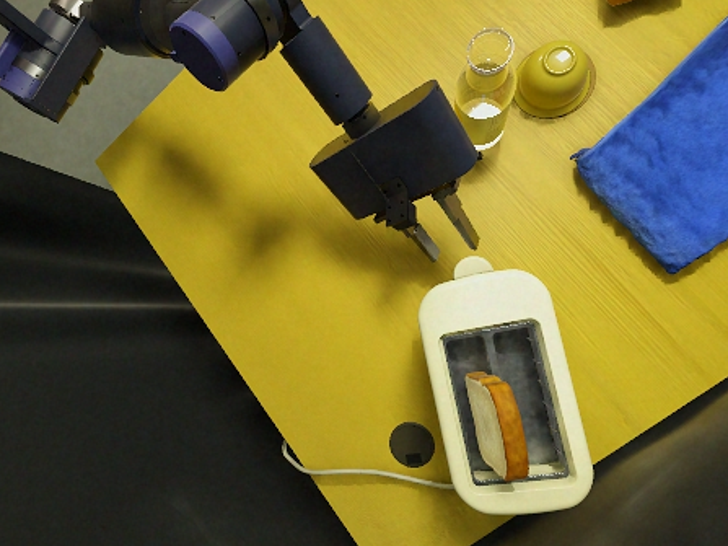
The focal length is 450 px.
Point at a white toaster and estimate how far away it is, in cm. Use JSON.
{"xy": [453, 315], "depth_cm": 42.8}
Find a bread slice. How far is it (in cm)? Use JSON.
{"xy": [500, 439], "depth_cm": 37.1}
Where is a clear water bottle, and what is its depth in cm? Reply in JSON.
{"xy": [478, 105], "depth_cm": 46.5}
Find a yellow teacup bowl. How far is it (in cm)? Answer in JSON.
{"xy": [554, 85], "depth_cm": 51.6}
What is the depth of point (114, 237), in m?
1.315
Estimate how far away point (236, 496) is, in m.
0.893
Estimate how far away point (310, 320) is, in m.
0.635
